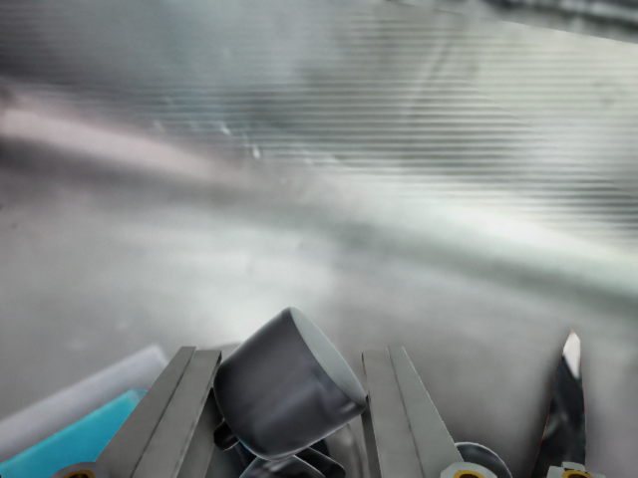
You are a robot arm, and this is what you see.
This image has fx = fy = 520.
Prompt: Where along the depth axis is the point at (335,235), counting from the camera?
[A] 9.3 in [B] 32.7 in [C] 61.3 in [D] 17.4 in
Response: [A]

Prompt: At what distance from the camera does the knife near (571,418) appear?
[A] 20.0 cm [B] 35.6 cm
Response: [A]

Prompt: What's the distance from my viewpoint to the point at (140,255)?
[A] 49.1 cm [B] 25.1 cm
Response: [B]

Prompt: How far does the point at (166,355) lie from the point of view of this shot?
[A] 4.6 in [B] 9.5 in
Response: [B]

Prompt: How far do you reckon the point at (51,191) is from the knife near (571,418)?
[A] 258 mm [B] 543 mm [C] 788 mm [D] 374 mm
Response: [A]

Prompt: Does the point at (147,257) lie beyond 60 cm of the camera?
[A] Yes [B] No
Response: [B]

